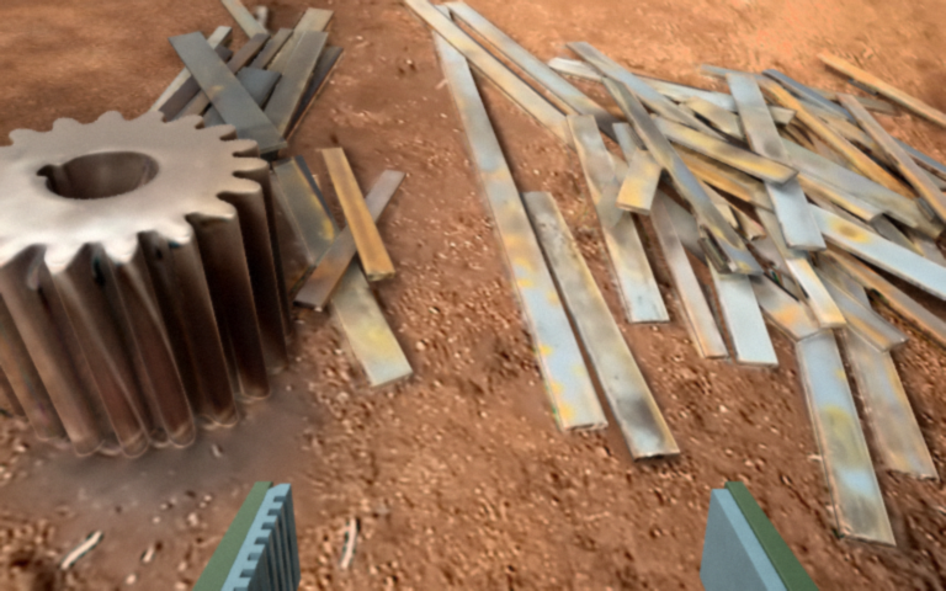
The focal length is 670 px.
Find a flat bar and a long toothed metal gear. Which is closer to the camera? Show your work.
Flat bar: pixel (303, 192), depth ~ 62.0 cm
Long toothed metal gear: pixel (90, 283), depth ~ 33.5 cm
Depths: 33.5 < 62.0
Closer to the camera: long toothed metal gear
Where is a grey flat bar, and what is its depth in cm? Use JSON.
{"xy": [607, 347], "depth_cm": 49.9}
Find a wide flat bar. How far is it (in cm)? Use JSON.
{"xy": [229, 96], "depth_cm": 71.7}
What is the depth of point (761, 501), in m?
0.415
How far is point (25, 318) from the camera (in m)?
0.334
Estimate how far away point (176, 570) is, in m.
0.356
